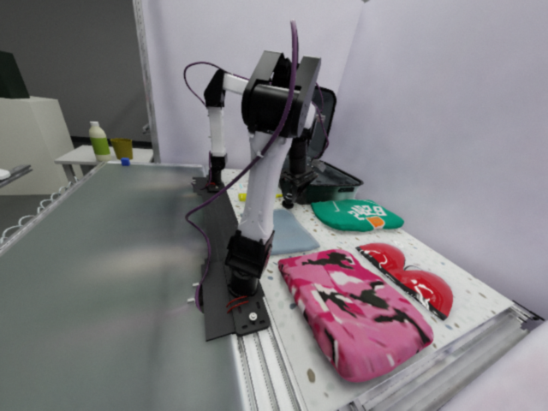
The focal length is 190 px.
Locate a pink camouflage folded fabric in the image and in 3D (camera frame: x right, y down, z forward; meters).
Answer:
(372, 318), at (0.193, 0.222, 0.366)

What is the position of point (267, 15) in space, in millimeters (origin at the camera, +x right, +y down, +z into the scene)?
(-31, -919, 900)

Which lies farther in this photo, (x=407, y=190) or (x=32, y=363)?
(x=407, y=190)

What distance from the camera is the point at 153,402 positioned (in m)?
0.255

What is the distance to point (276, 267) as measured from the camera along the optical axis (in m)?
0.513

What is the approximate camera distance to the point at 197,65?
0.901m

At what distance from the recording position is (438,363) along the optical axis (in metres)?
0.376

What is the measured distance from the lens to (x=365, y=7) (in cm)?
100.0

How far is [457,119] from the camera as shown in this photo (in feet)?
2.194

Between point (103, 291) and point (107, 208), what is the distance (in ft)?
1.157

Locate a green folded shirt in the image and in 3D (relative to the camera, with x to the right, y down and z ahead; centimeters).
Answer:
(346,209), at (31.6, 1.7, 81.2)

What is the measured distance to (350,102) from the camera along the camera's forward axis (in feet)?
3.643

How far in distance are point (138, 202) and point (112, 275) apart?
33.8 cm

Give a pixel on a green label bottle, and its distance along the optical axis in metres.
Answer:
[99, 150], 0.932 metres

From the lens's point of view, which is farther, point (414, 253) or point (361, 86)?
point (361, 86)

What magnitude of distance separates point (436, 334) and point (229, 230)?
585 millimetres

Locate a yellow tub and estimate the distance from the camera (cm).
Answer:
[122, 151], 99.5 cm

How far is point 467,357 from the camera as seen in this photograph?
0.425 metres

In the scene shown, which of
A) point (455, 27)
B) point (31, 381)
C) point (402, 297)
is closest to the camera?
point (31, 381)

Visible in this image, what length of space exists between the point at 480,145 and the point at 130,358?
1.065 meters

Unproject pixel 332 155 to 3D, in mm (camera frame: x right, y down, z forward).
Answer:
(400, -341, 1265)
